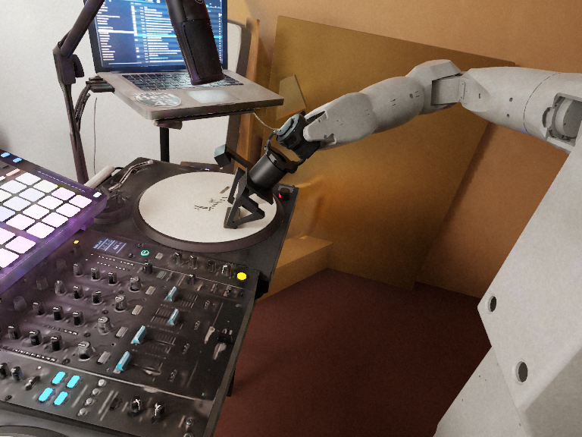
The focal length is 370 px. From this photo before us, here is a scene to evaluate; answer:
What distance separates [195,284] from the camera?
0.615 m

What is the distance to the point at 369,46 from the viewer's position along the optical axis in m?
1.556

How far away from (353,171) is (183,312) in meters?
1.430

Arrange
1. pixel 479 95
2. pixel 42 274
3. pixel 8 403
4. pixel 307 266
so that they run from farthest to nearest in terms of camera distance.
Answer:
pixel 307 266 > pixel 479 95 > pixel 42 274 > pixel 8 403

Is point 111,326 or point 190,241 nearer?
point 111,326

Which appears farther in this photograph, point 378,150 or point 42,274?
point 378,150

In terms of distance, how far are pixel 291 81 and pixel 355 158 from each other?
18.84 inches

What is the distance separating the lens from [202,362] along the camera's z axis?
498mm

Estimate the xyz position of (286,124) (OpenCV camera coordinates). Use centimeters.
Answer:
(-0.8, -17.0, 66.5)

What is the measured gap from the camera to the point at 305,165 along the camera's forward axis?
1.895m

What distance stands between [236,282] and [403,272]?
1643 millimetres

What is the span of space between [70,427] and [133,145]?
4.727ft

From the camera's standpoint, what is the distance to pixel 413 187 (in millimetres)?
1824

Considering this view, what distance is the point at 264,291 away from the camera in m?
0.707

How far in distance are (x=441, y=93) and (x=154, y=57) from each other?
697mm

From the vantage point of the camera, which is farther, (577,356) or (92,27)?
(92,27)

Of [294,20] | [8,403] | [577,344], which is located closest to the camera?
[577,344]

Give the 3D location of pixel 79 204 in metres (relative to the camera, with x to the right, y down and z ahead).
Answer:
(-0.369, -0.024, 0.637)

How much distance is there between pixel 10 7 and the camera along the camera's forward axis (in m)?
1.589

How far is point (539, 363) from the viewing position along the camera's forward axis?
42.7 centimetres

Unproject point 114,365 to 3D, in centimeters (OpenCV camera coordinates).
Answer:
(-22.7, 18.9, 47.1)

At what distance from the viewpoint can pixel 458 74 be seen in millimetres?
867

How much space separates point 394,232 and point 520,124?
1.329m
